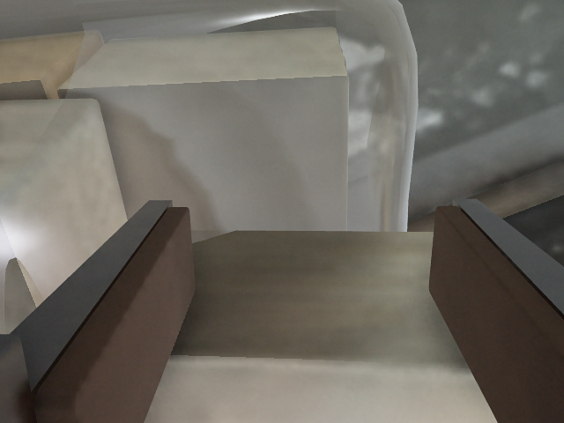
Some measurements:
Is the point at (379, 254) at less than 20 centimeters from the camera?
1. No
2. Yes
2
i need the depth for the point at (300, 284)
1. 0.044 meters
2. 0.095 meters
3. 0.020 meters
2
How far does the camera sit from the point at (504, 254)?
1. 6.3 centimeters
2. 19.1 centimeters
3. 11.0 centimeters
1
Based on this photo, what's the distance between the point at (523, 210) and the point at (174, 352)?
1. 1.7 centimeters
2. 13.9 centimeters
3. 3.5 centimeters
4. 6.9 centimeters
2
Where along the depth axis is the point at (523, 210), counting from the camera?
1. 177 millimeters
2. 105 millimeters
1
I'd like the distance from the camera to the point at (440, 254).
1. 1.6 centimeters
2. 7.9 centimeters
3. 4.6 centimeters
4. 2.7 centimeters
2
